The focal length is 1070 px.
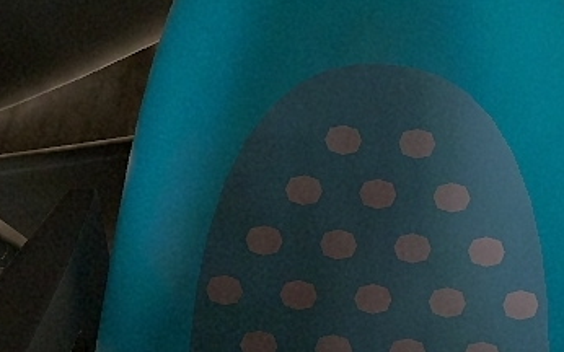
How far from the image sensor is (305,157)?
9.8 cm

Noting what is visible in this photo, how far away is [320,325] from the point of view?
3.86 inches

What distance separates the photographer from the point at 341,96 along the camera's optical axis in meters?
0.098

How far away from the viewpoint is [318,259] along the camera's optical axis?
3.85 inches

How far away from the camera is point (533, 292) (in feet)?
0.323

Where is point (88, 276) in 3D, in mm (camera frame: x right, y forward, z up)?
(-20, 111, -10)

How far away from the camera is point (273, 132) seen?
3.85 inches

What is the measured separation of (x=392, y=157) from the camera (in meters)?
0.098

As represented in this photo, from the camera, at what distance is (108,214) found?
23.0cm

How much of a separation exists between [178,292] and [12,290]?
1.5 centimetres

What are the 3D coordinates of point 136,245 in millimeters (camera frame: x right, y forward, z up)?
(-14, 102, -7)

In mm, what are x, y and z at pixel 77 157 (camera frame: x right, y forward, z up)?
(-42, 219, 4)

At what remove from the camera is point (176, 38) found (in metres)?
0.102

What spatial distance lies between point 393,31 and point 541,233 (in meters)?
0.023
